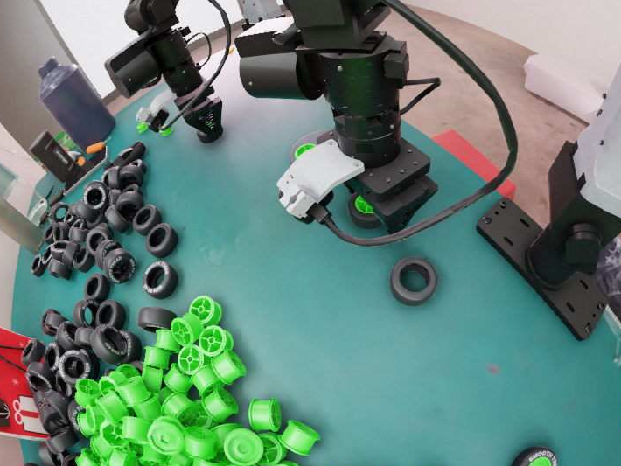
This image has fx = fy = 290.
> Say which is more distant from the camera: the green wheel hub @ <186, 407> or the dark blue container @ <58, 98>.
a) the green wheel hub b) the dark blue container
b
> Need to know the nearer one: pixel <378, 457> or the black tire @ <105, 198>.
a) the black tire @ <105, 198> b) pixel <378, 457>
b
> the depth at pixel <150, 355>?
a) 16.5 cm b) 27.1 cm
b
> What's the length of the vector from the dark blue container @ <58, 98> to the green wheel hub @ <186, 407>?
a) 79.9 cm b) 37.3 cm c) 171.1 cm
a
